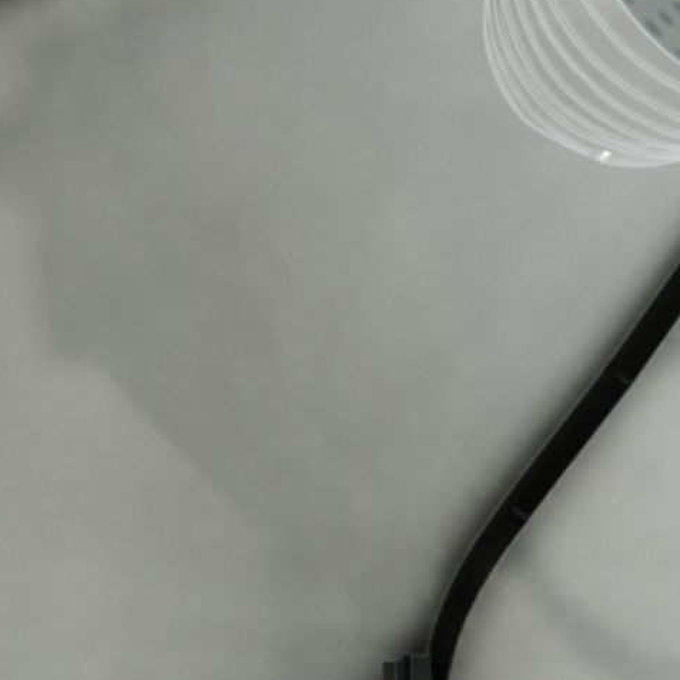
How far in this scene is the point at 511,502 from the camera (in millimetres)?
176

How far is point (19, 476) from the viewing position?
0.192m

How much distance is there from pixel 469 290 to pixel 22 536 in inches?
4.37

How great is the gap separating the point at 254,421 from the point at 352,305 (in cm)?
3.3

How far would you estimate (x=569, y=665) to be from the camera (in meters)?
0.189

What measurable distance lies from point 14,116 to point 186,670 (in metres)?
0.126

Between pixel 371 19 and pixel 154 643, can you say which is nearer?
pixel 371 19

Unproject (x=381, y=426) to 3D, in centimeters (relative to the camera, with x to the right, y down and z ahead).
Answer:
(0.9, 1.9, 18.4)

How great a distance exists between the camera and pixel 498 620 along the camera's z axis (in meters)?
0.188

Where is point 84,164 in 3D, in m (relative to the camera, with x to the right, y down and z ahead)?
(-0.054, -0.037, 0.180)

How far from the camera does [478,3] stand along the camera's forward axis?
16.8cm

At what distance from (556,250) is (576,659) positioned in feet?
0.298

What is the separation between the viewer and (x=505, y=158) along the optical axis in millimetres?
173

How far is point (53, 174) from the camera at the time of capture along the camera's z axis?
18.1cm

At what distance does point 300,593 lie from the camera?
0.191 metres
